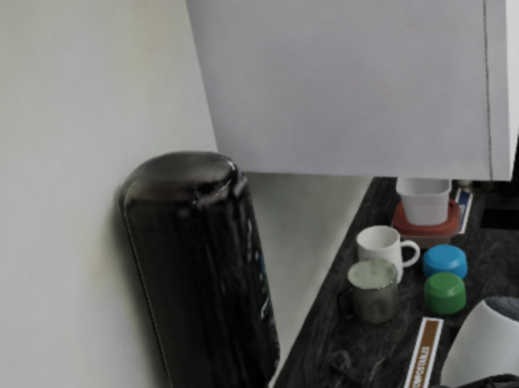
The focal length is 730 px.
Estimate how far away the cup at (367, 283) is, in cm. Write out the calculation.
Actual size ≈ 11.1 cm
Edges: (367, 258), (367, 322)
Size in pixels = 322 - 258 = 64 px
Distance from the camera = focal length * actual size / size in pixels = 730 * 11.1 / 64 = 126.6 cm
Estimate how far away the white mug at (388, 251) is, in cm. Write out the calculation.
Actual size ≈ 11.3 cm
Edges: (357, 233), (411, 265)
Size in pixels = sqrt((411 - 357)^2 + (265 - 233)^2) = 63 px
Distance from the camera = focal length * actual size / size in pixels = 730 * 11.3 / 63 = 130.9 cm
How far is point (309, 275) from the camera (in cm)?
117.0
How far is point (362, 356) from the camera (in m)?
1.208
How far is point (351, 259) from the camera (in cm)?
133.4
